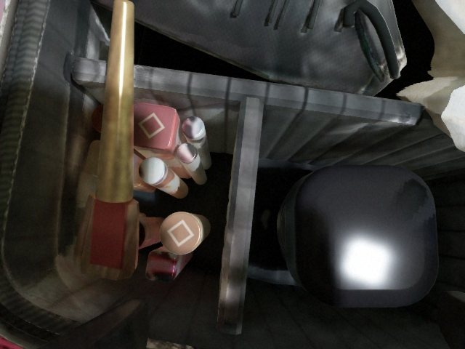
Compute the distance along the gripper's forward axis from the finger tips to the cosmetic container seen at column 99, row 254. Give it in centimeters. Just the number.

5

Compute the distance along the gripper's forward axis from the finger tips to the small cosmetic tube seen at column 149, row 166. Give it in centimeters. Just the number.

7

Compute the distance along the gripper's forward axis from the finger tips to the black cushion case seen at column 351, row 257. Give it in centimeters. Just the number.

7

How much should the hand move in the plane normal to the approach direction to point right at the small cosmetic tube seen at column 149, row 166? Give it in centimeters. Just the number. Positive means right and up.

(-5, 3)

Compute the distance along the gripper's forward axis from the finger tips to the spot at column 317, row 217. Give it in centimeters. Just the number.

8

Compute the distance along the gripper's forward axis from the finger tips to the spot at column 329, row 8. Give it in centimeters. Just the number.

5

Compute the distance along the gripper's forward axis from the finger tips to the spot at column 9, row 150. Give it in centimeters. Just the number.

3

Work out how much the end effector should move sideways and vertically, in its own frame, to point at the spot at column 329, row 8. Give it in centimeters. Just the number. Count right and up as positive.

(2, 9)

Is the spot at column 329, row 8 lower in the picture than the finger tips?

no

